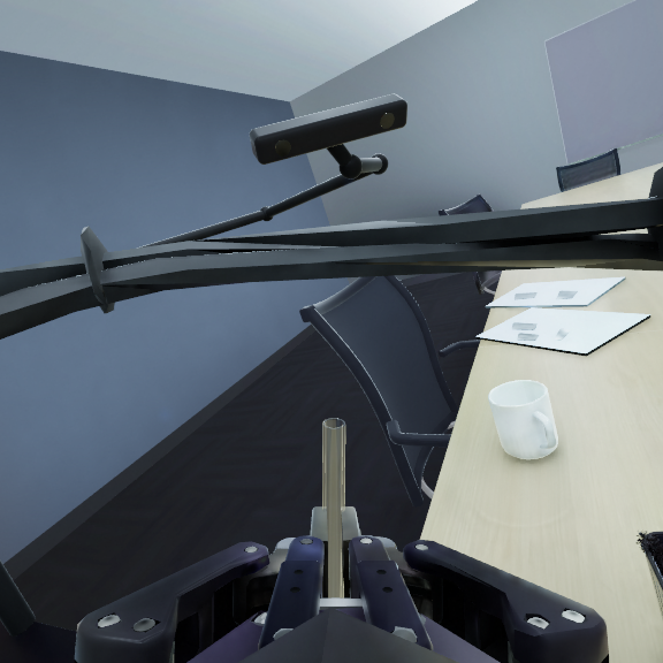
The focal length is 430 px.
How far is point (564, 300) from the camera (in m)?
1.139
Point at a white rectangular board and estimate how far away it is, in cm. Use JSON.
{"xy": [535, 330], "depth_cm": 101.6}
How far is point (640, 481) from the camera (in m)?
0.511
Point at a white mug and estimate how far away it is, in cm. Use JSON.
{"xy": [523, 434], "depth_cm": 59.3}
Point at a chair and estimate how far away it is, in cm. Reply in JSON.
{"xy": [411, 427], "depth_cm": 117.0}
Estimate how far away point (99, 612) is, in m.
0.108
